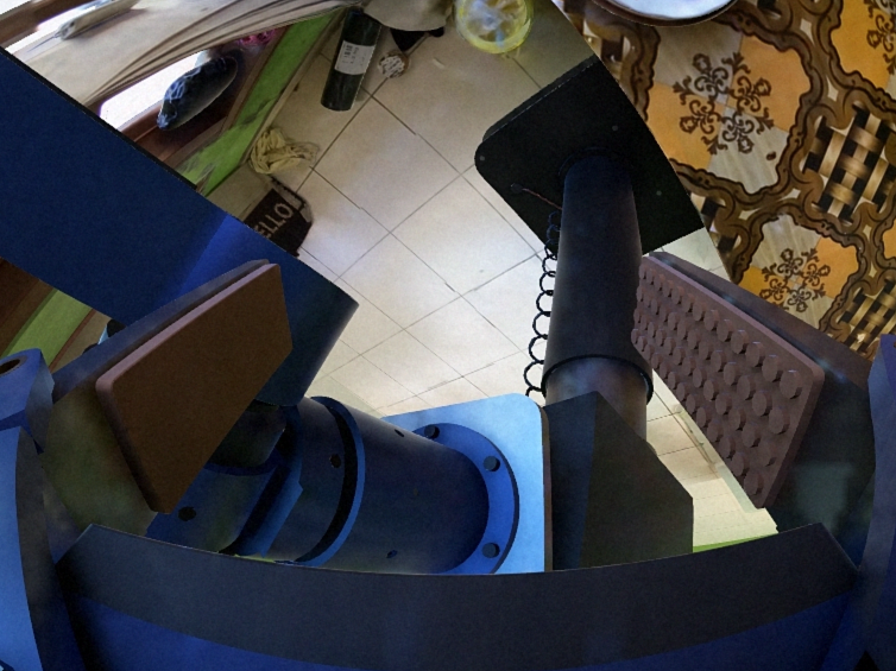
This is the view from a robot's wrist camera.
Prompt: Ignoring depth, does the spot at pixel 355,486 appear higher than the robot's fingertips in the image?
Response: No.

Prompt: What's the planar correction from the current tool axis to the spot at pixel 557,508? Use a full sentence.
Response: In the end effector's frame, pointing the fingers straight at the spot at pixel 557,508 calls for a shift of 8.2 cm right and 22.6 cm down.

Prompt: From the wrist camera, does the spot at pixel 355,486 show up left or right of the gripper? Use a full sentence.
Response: Compared with the jaws, the spot at pixel 355,486 is off to the left.

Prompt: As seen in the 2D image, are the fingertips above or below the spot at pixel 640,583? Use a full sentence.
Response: The fingertips appear above the spot at pixel 640,583 in the 2D image.

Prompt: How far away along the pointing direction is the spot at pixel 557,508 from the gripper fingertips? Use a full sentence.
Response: The axial distance from the jaws to the spot at pixel 557,508 is 15.0 cm.

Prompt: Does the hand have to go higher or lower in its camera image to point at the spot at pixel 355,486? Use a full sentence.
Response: To line up on the spot at pixel 355,486, the camera view shows the gripper should go down.

